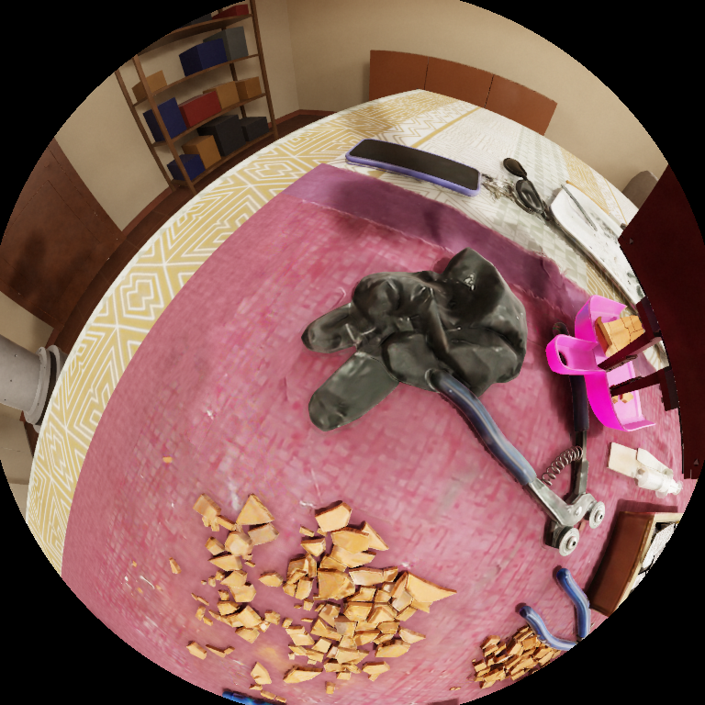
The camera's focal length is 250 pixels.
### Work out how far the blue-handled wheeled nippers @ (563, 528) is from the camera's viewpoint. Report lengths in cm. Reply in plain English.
10.4cm.

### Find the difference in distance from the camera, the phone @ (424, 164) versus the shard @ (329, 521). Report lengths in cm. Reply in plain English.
Looks like 11.7cm.

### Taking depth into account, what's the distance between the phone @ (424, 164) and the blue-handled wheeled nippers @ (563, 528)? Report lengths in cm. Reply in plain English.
Approximately 37.9cm.

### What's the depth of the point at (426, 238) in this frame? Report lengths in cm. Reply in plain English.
The camera is 20.1cm from the point at (426, 238).

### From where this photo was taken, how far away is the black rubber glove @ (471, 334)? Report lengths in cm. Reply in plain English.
Estimated at 13.5cm.

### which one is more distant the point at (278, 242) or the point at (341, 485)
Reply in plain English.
I'd go with the point at (278, 242).

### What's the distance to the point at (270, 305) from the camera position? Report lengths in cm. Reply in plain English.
Its depth is about 17.6cm.

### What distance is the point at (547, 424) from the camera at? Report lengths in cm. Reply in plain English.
About 14.2cm.

